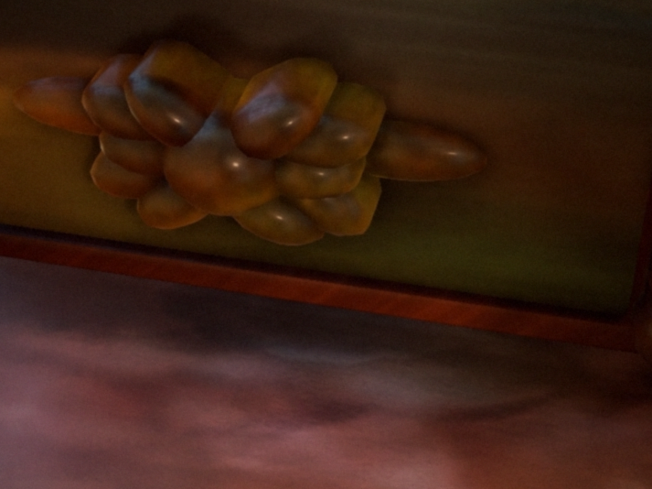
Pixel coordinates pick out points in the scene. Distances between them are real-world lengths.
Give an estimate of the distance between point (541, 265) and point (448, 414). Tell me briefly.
Between point (541, 265) and point (448, 414), the distance is 4.0 cm.
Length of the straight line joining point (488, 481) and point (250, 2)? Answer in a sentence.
Measured in 3D, the distance from point (488, 481) to point (250, 2) is 11.3 cm.
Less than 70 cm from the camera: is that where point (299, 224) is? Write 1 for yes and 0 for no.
1
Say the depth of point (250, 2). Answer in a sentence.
As far as I can tell, point (250, 2) is 31.2 cm from the camera.
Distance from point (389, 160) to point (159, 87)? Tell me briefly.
The straight-line distance between point (159, 87) and point (389, 160) is 5.2 cm.
